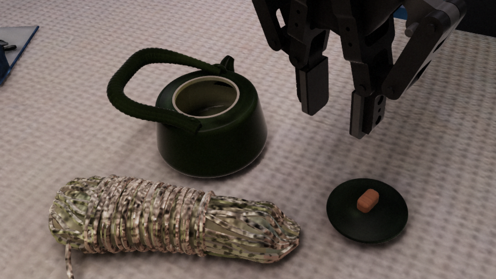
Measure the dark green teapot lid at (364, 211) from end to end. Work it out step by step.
Real size ≈ 6.1 cm
Endpoints: (326, 211), (408, 211)
Apparent size = 408 − 326 = 82 px
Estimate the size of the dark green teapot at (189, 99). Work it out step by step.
Real size ≈ 13.7 cm
Endpoints: (142, 48), (249, 163)
Apparent size = √((249 − 142)² + (163 − 48)²) = 157 px
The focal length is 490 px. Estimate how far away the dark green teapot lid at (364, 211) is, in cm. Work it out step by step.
Distance from the camera = focal length × real size / apparent size = 490 × 6.1 / 82 = 36.5 cm
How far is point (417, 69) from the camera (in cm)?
24.7
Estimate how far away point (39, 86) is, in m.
0.524
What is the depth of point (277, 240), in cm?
33.7
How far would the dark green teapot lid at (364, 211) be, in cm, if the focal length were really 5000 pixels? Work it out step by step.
Distance from the camera = focal length × real size / apparent size = 5000 × 6.1 / 82 = 372.0 cm
